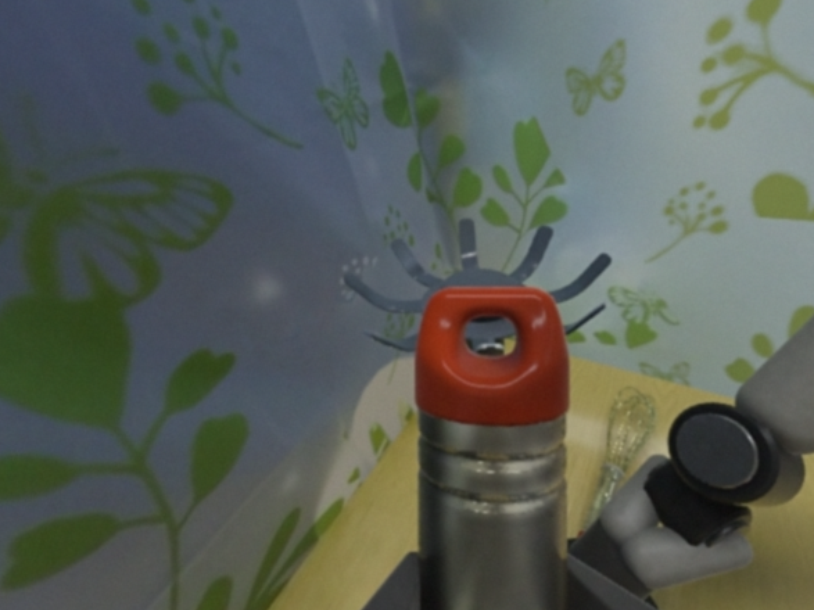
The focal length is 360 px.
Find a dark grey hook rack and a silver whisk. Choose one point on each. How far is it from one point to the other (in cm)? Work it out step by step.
Dark grey hook rack: pixel (541, 243), depth ≈ 15.2 cm
Silver whisk: pixel (522, 405), depth ≈ 5.2 cm
Gap in the image plane ≈ 4.9 cm
Depth gap = 15.2 − 5.2 = 10.0 cm
Total distance = √(gap in the image plane² + depth gap²) = √(4.9² + 10.0²) = 11.1 cm
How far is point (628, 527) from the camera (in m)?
0.284
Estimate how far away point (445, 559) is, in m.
0.055
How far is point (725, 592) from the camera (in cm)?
36.5
